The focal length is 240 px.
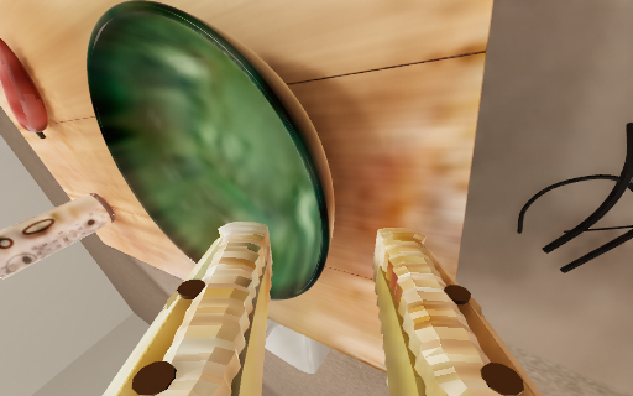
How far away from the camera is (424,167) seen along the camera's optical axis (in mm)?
138

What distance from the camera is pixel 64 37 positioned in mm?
250

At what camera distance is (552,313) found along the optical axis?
0.617 meters

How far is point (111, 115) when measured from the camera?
6.96 inches

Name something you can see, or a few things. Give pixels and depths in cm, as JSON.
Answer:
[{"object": "dark green bowl", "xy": [237, 134], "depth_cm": 18.4}, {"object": "bottle", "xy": [36, 234], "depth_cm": 37.6}]

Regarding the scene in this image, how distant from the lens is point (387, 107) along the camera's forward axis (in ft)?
0.431

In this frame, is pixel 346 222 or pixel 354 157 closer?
pixel 354 157

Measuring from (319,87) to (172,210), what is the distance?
176mm

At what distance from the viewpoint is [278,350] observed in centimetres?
90.3

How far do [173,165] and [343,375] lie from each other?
161.0 centimetres

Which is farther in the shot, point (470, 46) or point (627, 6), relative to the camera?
point (627, 6)

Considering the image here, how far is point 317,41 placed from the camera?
0.132 m

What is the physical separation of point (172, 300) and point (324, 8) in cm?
14.3

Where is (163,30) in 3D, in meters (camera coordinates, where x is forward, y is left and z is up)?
(0.127, 0.079, 0.087)

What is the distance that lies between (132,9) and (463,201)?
184 millimetres

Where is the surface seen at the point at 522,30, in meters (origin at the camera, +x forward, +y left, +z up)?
(0.402, -0.338, 0.275)

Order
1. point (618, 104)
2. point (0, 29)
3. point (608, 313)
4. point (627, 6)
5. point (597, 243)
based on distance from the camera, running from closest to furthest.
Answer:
point (0, 29) < point (627, 6) < point (618, 104) < point (597, 243) < point (608, 313)

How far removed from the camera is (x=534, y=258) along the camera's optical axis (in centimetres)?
57.0
